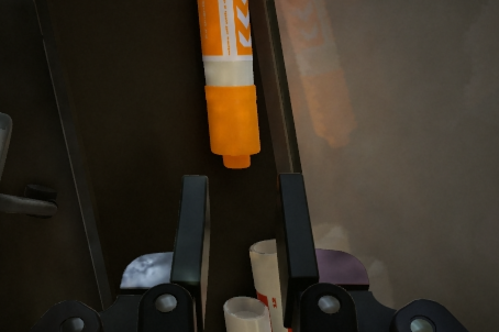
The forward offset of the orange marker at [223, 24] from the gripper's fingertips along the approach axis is 5.9 cm.
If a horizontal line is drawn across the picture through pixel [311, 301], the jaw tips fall above it.
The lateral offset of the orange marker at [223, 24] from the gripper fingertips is 0.6 cm to the left.
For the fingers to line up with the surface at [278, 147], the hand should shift 1.6 cm to the right.
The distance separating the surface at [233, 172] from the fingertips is 4.9 cm.
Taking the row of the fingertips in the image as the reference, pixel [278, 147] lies above it.
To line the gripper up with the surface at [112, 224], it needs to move 4.5 cm to the left.
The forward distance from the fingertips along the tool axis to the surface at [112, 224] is 1.4 cm.
